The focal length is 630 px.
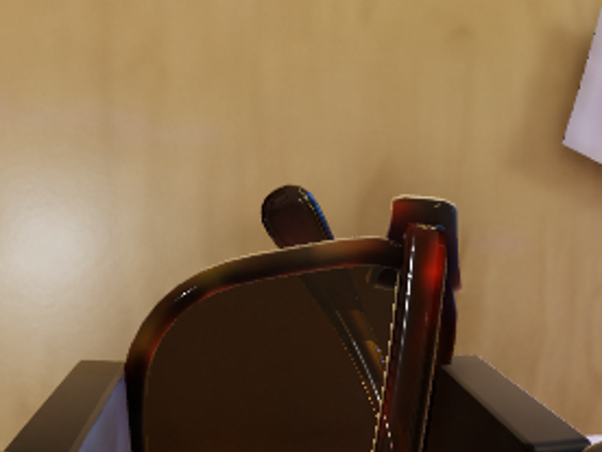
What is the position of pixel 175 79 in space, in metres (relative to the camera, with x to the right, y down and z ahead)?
(-0.026, -0.031, 0.127)

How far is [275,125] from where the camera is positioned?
0.426ft

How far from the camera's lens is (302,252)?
0.08m

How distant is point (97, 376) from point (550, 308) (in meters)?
0.10

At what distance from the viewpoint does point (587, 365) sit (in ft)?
0.46

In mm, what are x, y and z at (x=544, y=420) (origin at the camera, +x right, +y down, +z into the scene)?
(27, 21, 65)

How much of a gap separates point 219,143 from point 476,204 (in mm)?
57

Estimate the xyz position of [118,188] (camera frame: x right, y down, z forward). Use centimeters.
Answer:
(-3.8, -0.8, 12.8)

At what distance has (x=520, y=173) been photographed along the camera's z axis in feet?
0.44

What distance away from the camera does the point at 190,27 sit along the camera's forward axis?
12.7 cm

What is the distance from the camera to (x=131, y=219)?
129 millimetres

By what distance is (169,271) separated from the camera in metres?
0.13

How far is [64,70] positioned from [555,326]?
123 mm

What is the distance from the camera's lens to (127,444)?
83 millimetres

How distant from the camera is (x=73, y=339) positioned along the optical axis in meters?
0.13
